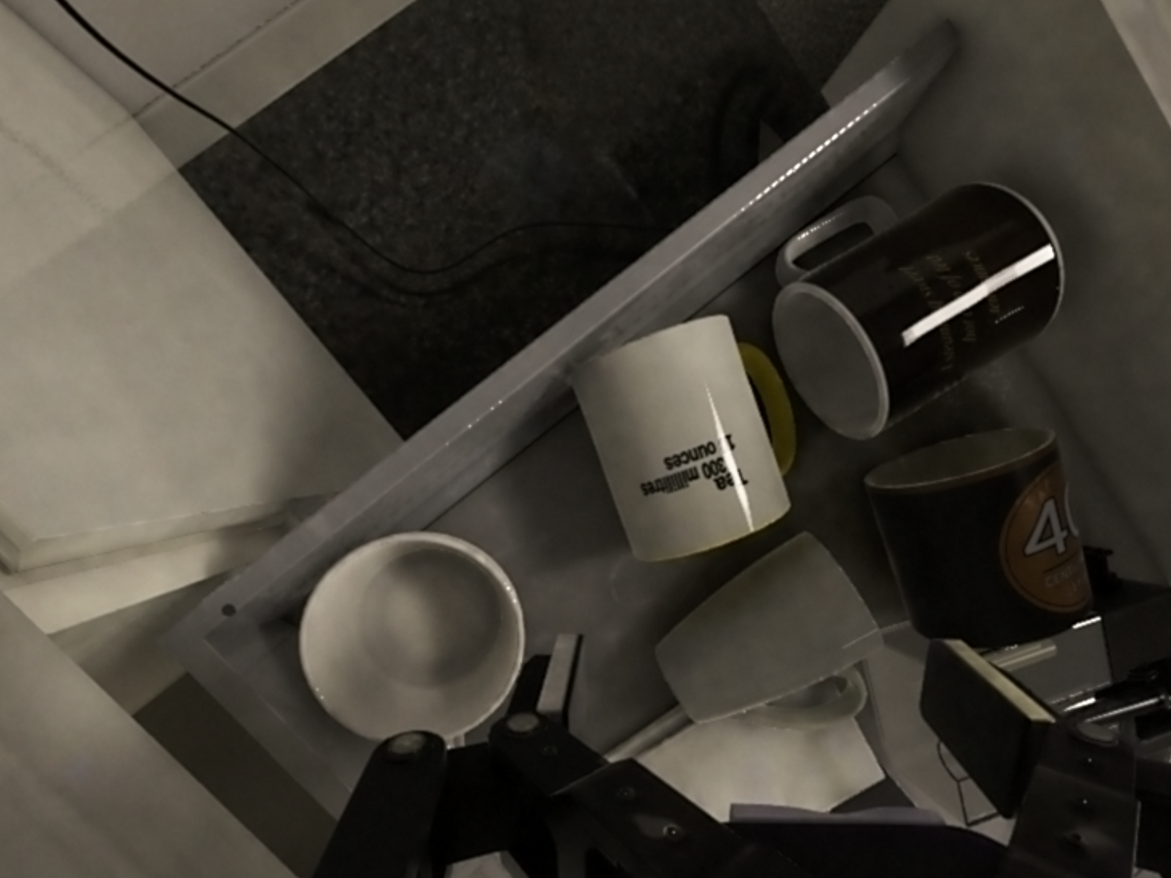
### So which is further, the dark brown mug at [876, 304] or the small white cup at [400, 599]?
the small white cup

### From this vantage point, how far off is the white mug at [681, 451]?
approx. 26.0 centimeters

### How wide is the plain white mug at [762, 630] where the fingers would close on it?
approx. 10.3 centimeters

